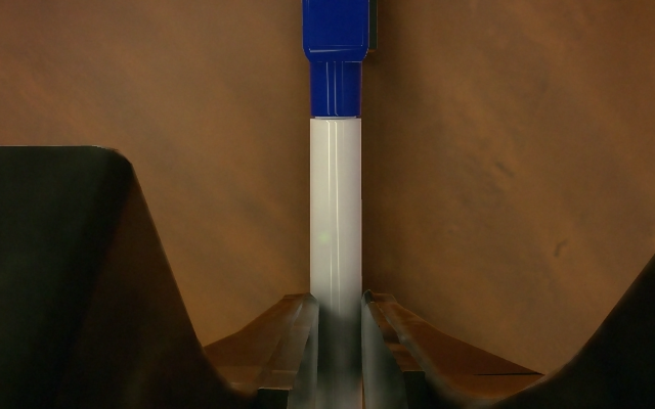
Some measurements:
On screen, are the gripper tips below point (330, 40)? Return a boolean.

true

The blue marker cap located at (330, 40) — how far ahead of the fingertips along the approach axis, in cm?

2

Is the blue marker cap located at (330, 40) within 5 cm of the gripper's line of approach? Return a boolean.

true

